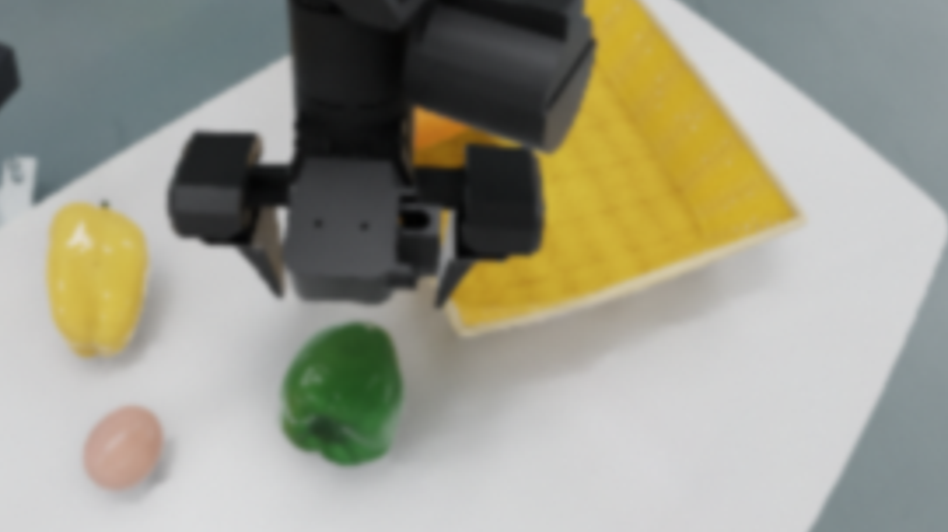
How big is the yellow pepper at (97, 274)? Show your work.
Actual size ~ 9.7 cm
Edges: (97, 206), (97, 352)
Apparent size = 352 - 206 = 146 px
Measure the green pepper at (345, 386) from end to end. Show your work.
Actual size ~ 9.2 cm
Edges: (322, 457), (367, 322)
Apparent size = sqrt((367 - 322)**2 + (457 - 322)**2) = 142 px
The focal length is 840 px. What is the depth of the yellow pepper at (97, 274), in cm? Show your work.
Distance = focal length * actual size / apparent size = 840 * 9.7 / 146 = 55.8 cm
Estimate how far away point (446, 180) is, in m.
0.42
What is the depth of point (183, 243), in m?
0.62
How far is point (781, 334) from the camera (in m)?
0.66
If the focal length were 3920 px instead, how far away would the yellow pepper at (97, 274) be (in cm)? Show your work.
Distance = focal length * actual size / apparent size = 3920 * 9.7 / 146 = 260.4 cm
